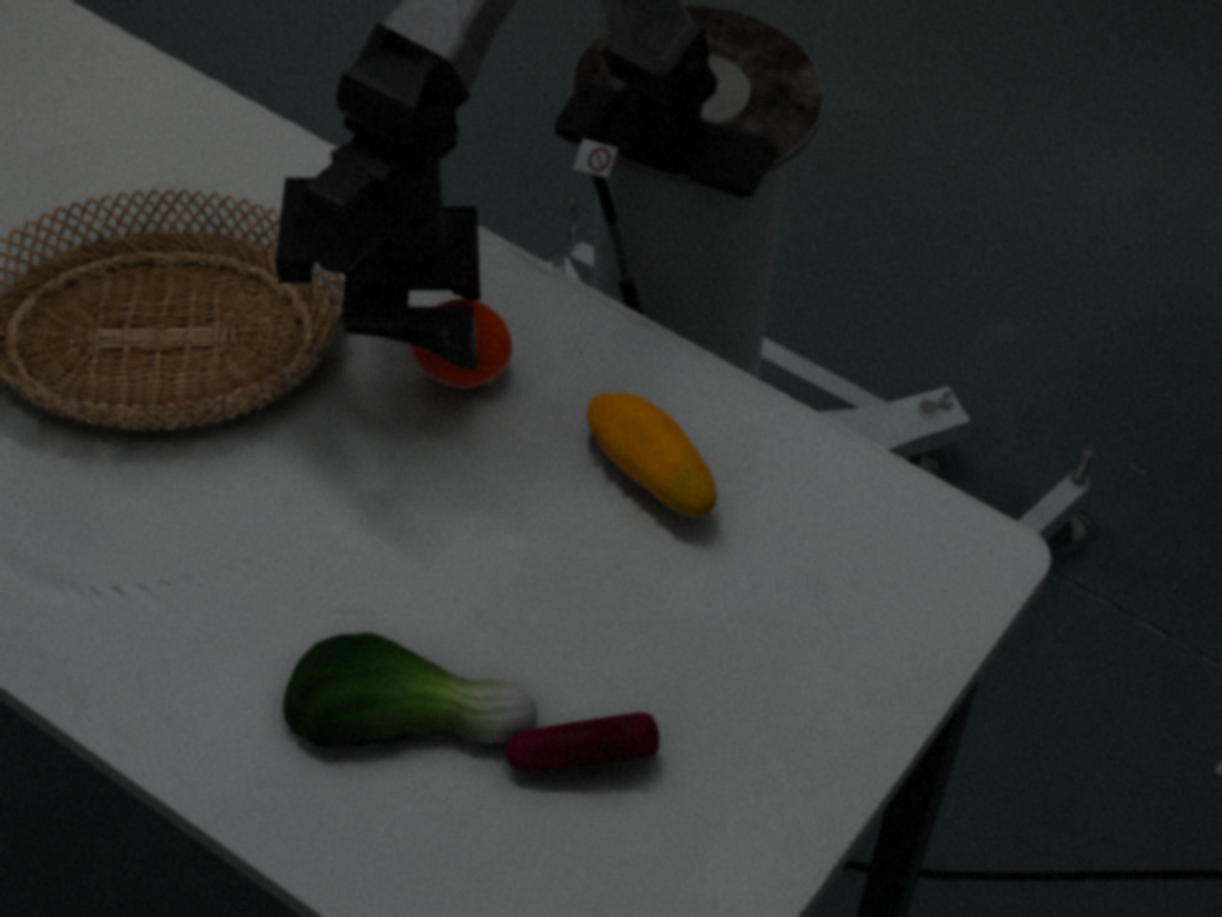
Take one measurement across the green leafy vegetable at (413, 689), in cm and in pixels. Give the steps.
Actual span ≈ 17.2 cm
Edge pixels: (286, 689), (522, 689)
Span in pixels = 522 - 286 = 236 px
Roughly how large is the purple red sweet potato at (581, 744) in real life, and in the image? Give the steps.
Actual span ≈ 11.1 cm
Edge pixels: (506, 755), (658, 733)
Span in pixels = sqrt((658 - 506)^2 + (755 - 733)^2) = 154 px
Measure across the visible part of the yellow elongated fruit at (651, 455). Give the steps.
Actual span ≈ 5.6 cm
Edge pixels: (630, 477), (679, 427)
Span in pixels = sqrt((679 - 630)^2 + (477 - 427)^2) = 70 px
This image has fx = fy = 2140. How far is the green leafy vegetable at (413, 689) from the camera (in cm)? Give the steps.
Distance from the camera = focal length * actual span / span in pixels = 2140 * 17.2 / 236 = 156.0 cm
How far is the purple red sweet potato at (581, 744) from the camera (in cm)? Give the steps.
Distance from the camera = focal length * actual span / span in pixels = 2140 * 11.1 / 154 = 154.2 cm
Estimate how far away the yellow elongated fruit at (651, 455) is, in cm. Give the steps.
Distance from the camera = focal length * actual span / span in pixels = 2140 * 5.6 / 70 = 171.2 cm
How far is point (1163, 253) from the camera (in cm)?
295.9
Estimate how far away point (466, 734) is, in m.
1.552
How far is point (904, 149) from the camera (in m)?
3.072
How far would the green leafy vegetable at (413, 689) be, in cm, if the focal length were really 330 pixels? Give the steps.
Distance from the camera = focal length * actual span / span in pixels = 330 * 17.2 / 236 = 24.1 cm
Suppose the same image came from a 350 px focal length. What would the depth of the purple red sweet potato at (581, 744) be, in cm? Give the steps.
Distance from the camera = focal length * actual span / span in pixels = 350 * 11.1 / 154 = 25.2 cm
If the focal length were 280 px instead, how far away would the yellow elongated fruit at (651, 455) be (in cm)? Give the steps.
Distance from the camera = focal length * actual span / span in pixels = 280 * 5.6 / 70 = 22.4 cm
